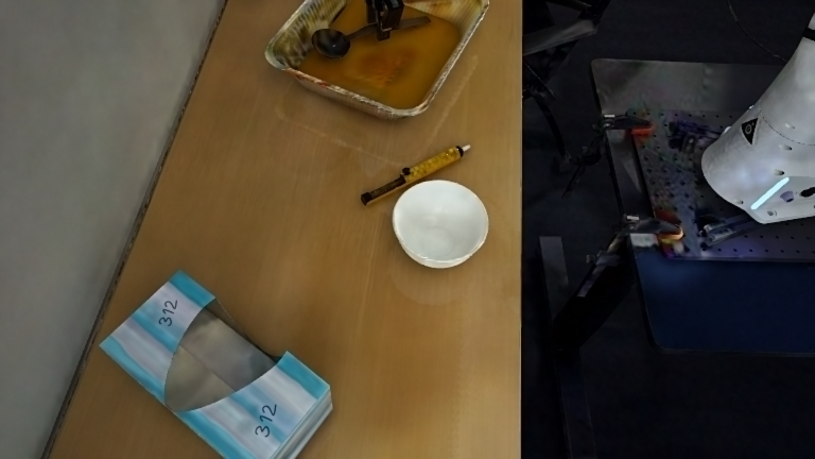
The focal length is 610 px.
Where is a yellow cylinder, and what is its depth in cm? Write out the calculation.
Location: (404, 177)
Endpoints: (360, 199), (458, 149)
Apparent size = √((458 - 360)² + (199 - 149)²) = 110 px
True size ≈ 16.9 cm
Depth = focal length × true size / apparent size = 610 × 16.9 / 110 = 93.7 cm
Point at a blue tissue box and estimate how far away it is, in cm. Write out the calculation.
Location: (274, 403)
Endpoints: (139, 308), (305, 445)
Apparent size = √((305 - 139)² + (445 - 308)²) = 215 px
True size ≈ 23.9 cm
Depth = focal length × true size / apparent size = 610 × 23.9 / 215 = 67.8 cm
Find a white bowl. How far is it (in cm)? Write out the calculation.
Location: (445, 232)
Endpoints: (407, 190), (472, 254)
Apparent size = √((472 - 407)² + (254 - 190)²) = 91 px
True size ≈ 12.6 cm
Depth = focal length × true size / apparent size = 610 × 12.6 / 91 = 84.5 cm
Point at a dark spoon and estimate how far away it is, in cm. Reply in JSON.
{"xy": [326, 46], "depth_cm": 102.3}
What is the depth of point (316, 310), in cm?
79.2
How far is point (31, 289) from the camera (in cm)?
66.7
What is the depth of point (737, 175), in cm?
93.0
